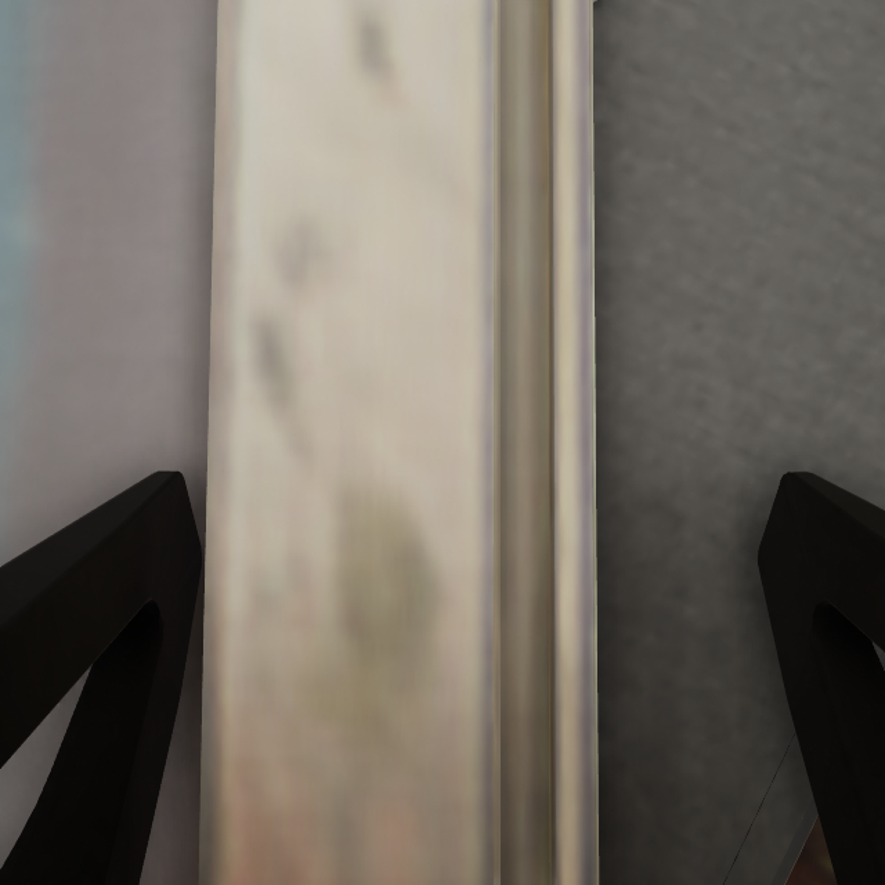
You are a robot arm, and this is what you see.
What lateral correction lines the TCP up with the spot at pixel column 69, row 127? Report lengths in meters. Answer in a sentence. Taken left-right from the claw, the spot at pixel column 69, row 127 is located 0.052 m left.
Which direction, left or right, aligns the end effector with the spot at pixel column 3, row 387? Answer in a sentence. With the gripper as reference, the spot at pixel column 3, row 387 sits to the left.
Left of the end effector or right of it, where's the spot at pixel column 228, row 68? Answer in a sentence. Relative to my fingers, the spot at pixel column 228, row 68 is on my left.
